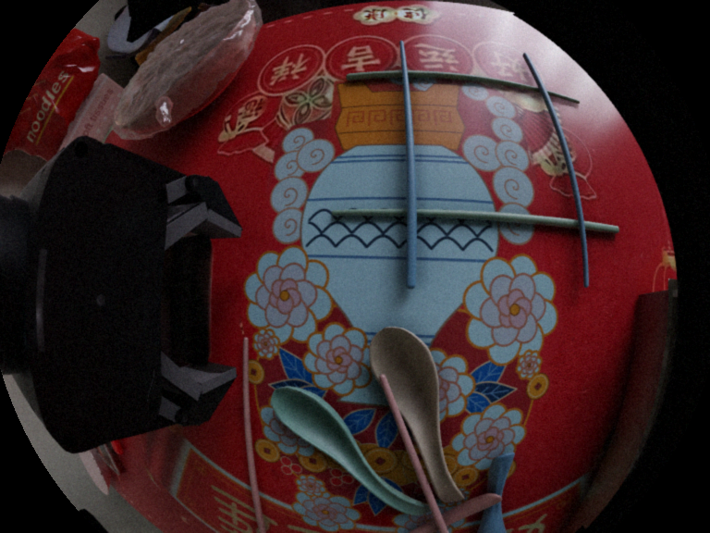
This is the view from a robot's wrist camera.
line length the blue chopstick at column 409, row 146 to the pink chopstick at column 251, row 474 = 10.9 inches
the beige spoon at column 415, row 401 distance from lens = 5.5 inches
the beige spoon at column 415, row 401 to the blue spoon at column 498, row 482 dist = 3.7 inches
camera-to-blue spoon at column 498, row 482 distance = 4.3 inches
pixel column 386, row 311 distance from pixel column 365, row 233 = 2.0 inches
